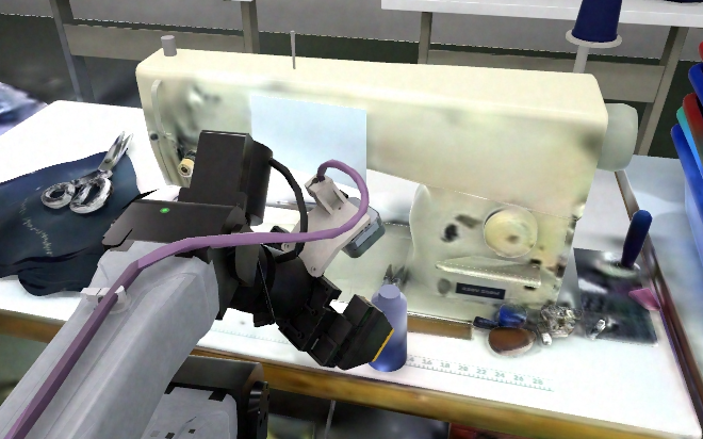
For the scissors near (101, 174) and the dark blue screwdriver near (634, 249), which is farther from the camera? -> The scissors
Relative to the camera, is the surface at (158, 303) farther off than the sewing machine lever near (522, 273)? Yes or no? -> No
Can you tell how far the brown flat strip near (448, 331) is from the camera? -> Roughly 702mm
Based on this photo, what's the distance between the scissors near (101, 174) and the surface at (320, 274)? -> Roughly 609mm
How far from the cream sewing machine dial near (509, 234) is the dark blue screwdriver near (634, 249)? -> Roughly 224mm
